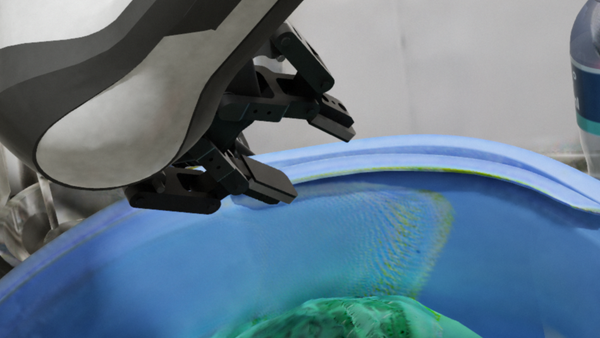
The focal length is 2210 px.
Query: From where this photo was taken, how far away is the surface at 244,166? A rough figure will do.
Result: 1.2 m
Query: Please report the distance between the lens and the surface at 399,212. A rough figure will do.
Result: 1.4 m
Query: How far is the surface at 417,28 from me, looking through this camera? A rough figure will do.
Result: 1.6 m
Query: From the camera's point of view, how much farther is the surface at 568,101 than the surface at 379,169? A rough figure will do.
Result: 0.2 m
Query: I'm checking: the surface at 16,309 further than 0.6 m from the camera?
Result: yes
